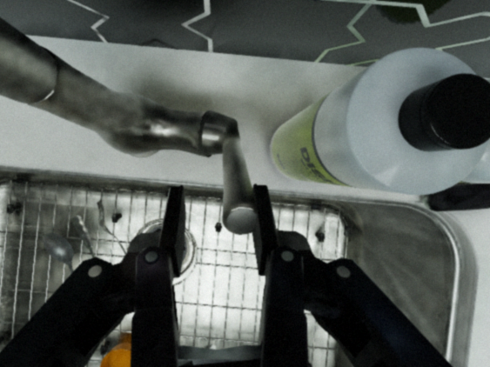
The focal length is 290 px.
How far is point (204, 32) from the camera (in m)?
0.248
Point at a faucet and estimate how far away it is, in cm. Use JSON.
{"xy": [129, 126], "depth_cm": 20.5}
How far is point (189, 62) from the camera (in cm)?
29.0
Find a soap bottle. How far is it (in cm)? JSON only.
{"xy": [340, 130], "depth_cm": 12.4}
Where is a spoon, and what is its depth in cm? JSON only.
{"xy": [50, 245], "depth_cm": 49.9}
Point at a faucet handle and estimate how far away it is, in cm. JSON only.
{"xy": [227, 135], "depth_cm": 20.8}
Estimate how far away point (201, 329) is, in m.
0.540
